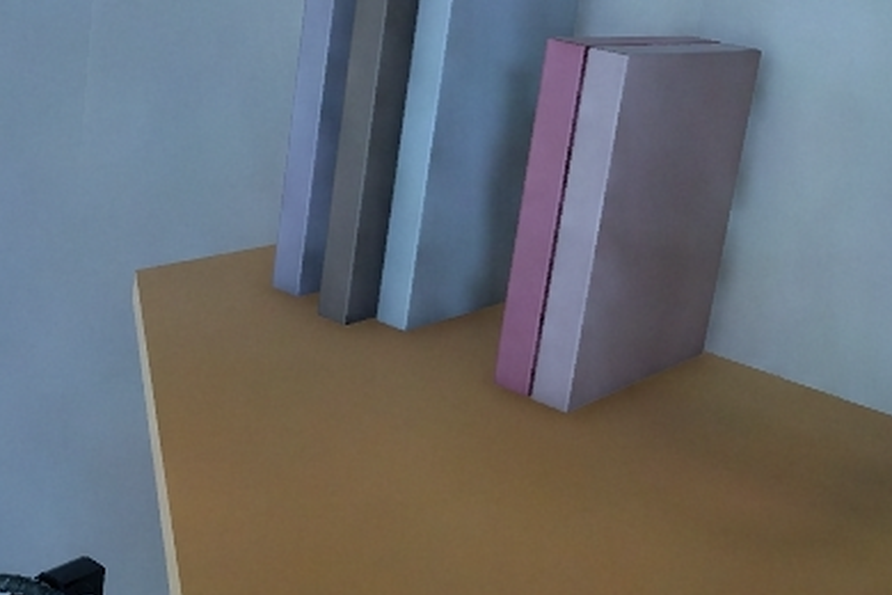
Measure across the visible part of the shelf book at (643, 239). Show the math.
Real size ≈ 20.5 cm
Edge pixels: (618, 391), (676, 45)
Apparent size = √((676 - 618)² + (391 - 45)²) = 351 px
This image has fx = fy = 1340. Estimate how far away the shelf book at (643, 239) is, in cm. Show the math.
Distance from the camera = focal length · real size / apparent size = 1340 · 20.5 / 351 = 78.3 cm
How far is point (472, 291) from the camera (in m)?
0.890
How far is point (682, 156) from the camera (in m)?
0.778
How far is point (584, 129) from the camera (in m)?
0.718
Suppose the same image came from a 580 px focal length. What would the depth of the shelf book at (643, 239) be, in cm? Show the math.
Distance from the camera = focal length · real size / apparent size = 580 · 20.5 / 351 = 33.9 cm
